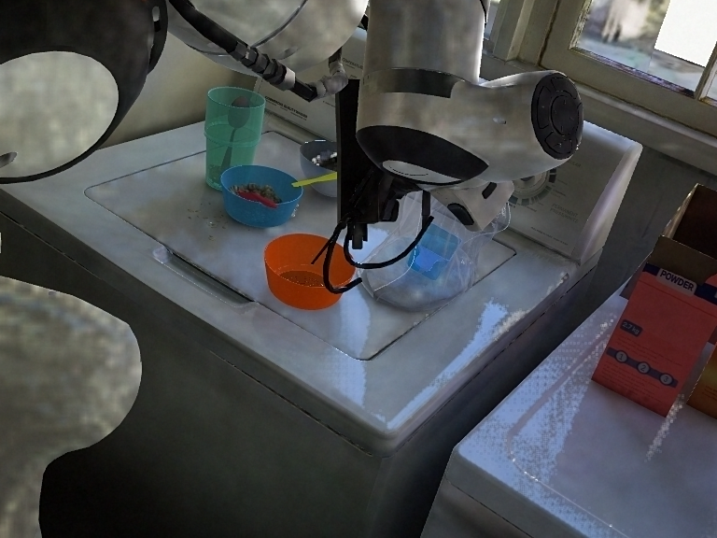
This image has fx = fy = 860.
Q: At what distance from the camera does the surface at (230, 431) appear? No need to be exact.
A: 1.1 meters
Q: Between the blue bowl seen at (260, 216) and the detergent box seen at (642, 355), what's the distance? No need to be exact.
A: 0.5 meters
Q: how far away is the green cup seen at (234, 125) from the camera in this shot
No need to be exact.
A: 1.2 meters
Q: Compute the depth of the surface at (107, 309) in camera coordinates. No need to be exact.
A: 1.1 meters
